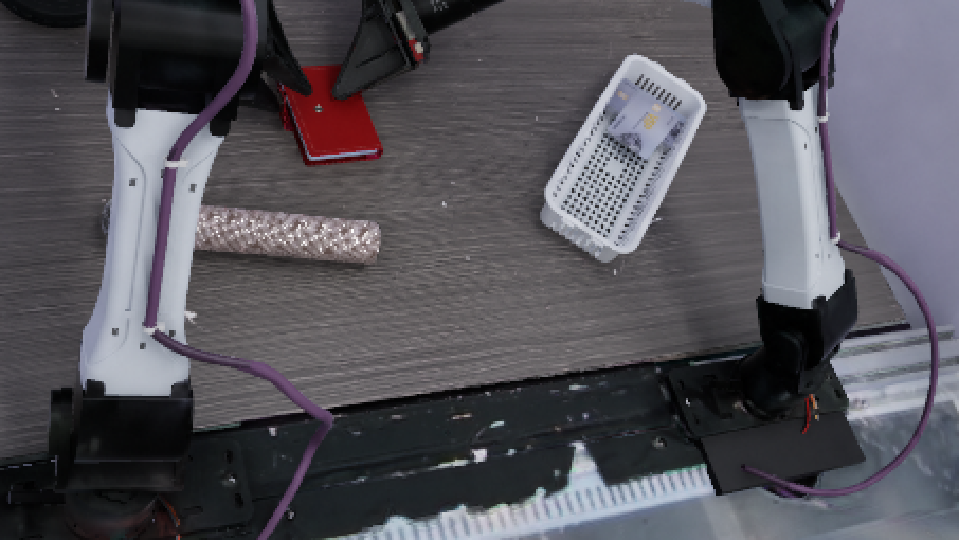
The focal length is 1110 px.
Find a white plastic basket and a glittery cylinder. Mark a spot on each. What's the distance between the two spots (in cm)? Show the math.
White plastic basket: at (570, 231), depth ≈ 109.7 cm
Glittery cylinder: at (293, 229), depth ≈ 95.3 cm
Difference in the image plane ≈ 24.8 cm
Depth difference = 109.7 - 95.3 = 14.4 cm
Total distance = √(difference in the image plane² + depth difference²) = √(24.8² + 14.4²) = 28.7 cm
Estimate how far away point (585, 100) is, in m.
1.237
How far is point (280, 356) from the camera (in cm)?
92.8
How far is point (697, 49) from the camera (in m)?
1.361
